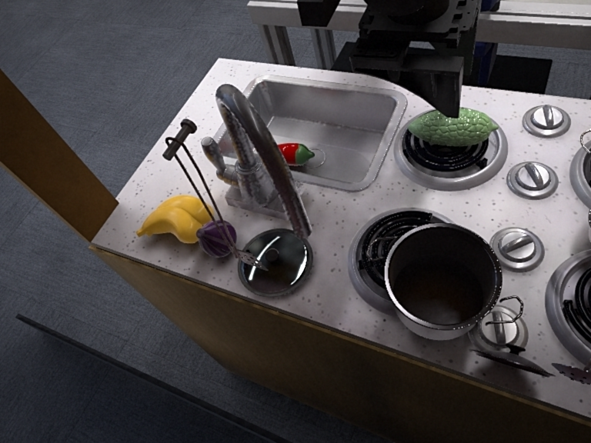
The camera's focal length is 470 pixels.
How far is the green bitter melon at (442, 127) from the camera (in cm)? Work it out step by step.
Actual span ~ 9.9 cm
Edge pixels: (407, 127), (498, 127)
Apparent span = 498 - 407 = 91 px
Depth = focal length * actual span / apparent span = 470 * 9.9 / 91 = 51.1 cm
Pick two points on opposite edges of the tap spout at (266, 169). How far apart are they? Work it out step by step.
Actual span ~ 15.7 cm
Edge pixels: (221, 85), (303, 238)
Apparent span = sqrt((303 - 221)**2 + (238 - 85)**2) = 174 px
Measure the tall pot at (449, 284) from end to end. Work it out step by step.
Actual span ~ 9.7 cm
Edge pixels: (416, 227), (469, 329)
Apparent span = sqrt((469 - 416)**2 + (329 - 227)**2) = 115 px
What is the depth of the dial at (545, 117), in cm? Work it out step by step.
Actual span ~ 3.5 cm
Edge pixels: (534, 111), (560, 125)
Apparent span = sqrt((560 - 534)**2 + (125 - 111)**2) = 30 px
Depth = focal length * actual span / apparent span = 470 * 3.5 / 30 = 54.8 cm
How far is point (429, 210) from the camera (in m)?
0.52
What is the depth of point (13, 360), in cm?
121.2
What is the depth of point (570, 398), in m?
0.40
